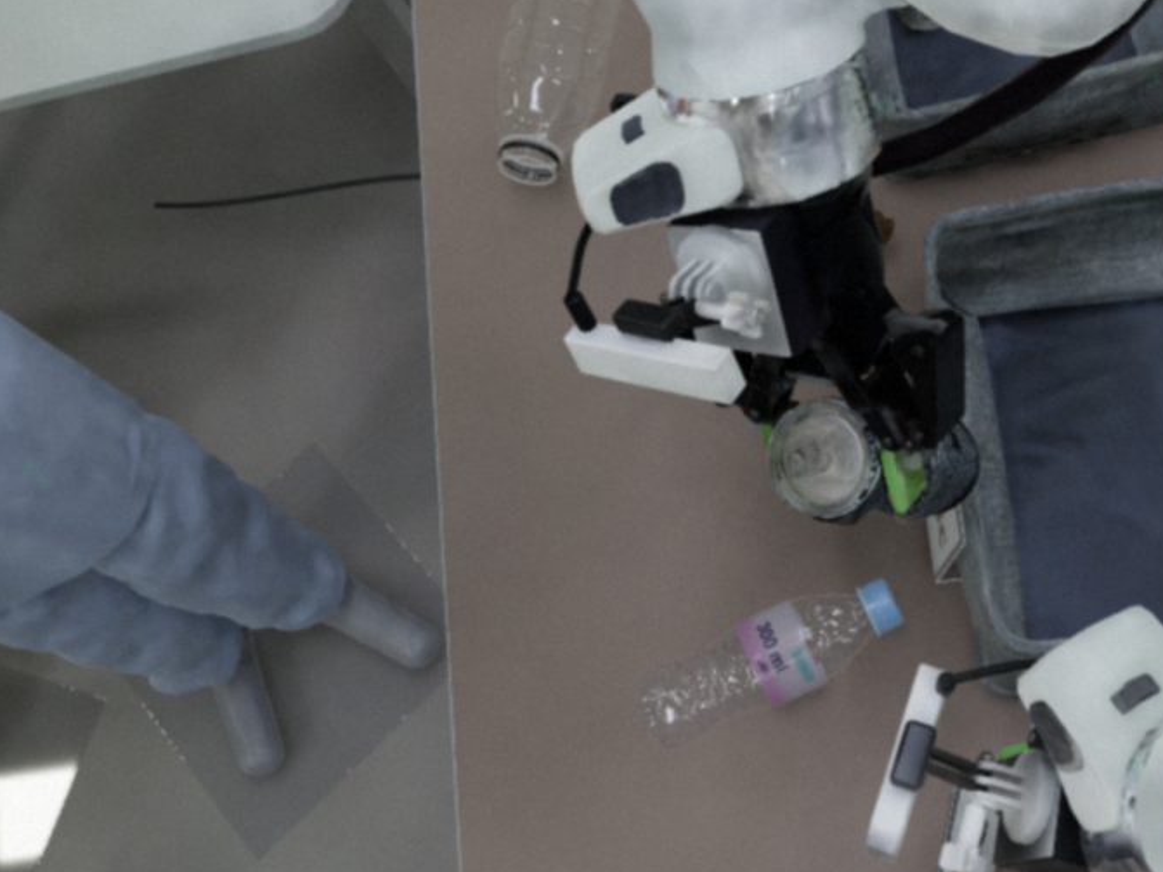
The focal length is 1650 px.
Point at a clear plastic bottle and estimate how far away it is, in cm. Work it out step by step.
Location: (720, 682)
Edges: (641, 719), (868, 612)
Apparent size = sqrt((868 - 641)**2 + (719 - 612)**2) = 251 px
Actual size ~ 15.2 cm
Depth = focal length * actual size / apparent size = 1650 * 15.2 / 251 = 99.9 cm
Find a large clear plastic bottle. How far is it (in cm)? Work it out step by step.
Location: (560, 37)
Edges: (506, 21), (609, 45)
Apparent size = sqrt((609 - 506)**2 + (45 - 21)**2) = 106 px
Actual size ~ 7.6 cm
Depth = focal length * actual size / apparent size = 1650 * 7.6 / 106 = 118.3 cm
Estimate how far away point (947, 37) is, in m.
1.160
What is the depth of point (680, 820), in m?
1.015
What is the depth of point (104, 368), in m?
2.298
